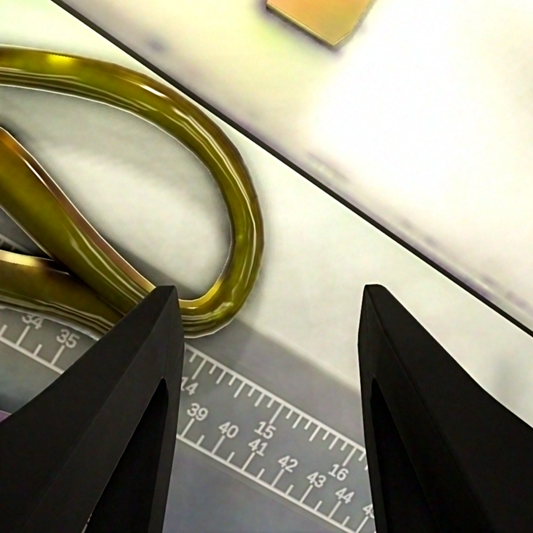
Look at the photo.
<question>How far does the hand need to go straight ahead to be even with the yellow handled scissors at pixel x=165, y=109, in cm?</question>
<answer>Roughly 5.6 cm.</answer>
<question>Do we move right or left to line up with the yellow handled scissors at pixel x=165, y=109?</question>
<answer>Going by the photo, left.</answer>
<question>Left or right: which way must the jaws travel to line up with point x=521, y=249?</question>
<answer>The answer is right.</answer>
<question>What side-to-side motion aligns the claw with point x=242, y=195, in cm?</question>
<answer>Looks like 0.8 cm to the left.</answer>
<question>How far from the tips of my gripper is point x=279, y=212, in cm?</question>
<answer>The fingertips are 5.7 cm from point x=279, y=212.</answer>
